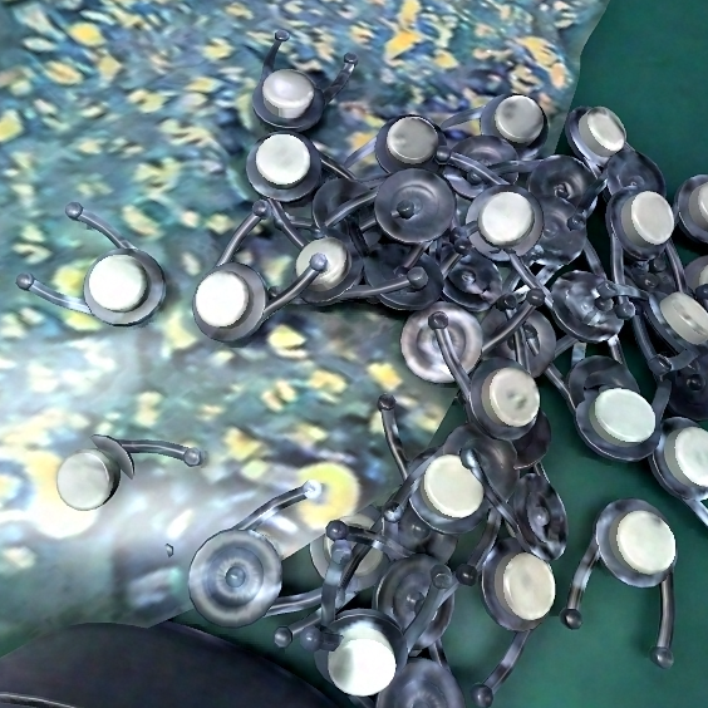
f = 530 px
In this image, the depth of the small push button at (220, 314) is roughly 10.4cm.
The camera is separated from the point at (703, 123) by 14.0cm.
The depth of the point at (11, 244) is 11.5cm.
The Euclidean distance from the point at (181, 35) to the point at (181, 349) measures 8.0cm.
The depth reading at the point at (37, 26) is 12.3cm.
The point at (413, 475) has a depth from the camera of 10.1cm.
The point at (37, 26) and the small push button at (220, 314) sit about 8.8cm from each other.
